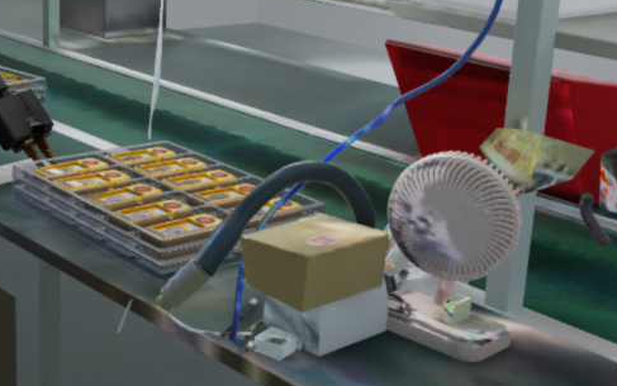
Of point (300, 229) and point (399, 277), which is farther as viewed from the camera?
point (399, 277)

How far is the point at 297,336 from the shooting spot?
1.60 meters

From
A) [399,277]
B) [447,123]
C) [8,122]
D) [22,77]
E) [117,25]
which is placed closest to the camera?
[399,277]

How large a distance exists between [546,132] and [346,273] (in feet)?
3.05

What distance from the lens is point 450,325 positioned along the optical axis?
165.0 centimetres

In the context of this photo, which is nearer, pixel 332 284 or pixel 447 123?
pixel 332 284

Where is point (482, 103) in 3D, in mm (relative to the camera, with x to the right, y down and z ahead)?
(365, -190, 2421)

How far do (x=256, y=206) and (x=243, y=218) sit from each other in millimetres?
25

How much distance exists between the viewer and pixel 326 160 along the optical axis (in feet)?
5.50

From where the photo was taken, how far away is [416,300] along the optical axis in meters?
1.73

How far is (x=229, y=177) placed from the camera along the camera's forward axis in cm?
214.3

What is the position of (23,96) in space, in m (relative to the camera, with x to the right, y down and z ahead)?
(-0.569, -0.192, 2.248)

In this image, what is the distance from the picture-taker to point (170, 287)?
1410 millimetres

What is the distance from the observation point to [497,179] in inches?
61.14

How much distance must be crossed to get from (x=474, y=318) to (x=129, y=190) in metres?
0.69

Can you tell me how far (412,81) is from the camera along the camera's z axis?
2.54 metres

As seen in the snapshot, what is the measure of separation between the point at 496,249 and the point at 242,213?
369 millimetres
